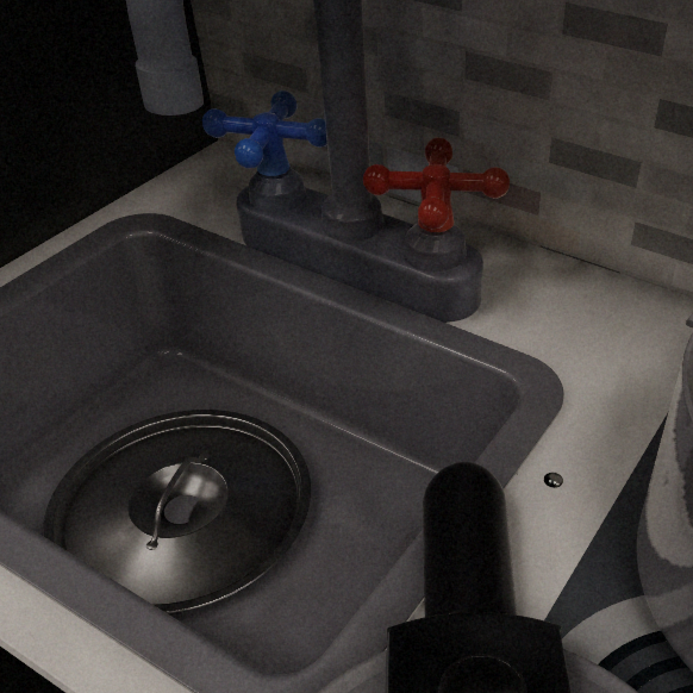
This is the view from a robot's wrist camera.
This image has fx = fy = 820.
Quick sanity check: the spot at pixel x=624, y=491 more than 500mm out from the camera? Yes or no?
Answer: no
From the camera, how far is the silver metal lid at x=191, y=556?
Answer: Depth: 360mm.
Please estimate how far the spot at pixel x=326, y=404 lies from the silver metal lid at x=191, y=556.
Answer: 104mm
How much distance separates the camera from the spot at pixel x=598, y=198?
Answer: I'd estimate 372mm.
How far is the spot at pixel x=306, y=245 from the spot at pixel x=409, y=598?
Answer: I'd say 190mm.
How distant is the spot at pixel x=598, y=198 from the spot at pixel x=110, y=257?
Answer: ~240mm
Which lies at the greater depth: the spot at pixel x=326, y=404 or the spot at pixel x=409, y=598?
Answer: Farther: the spot at pixel x=326, y=404
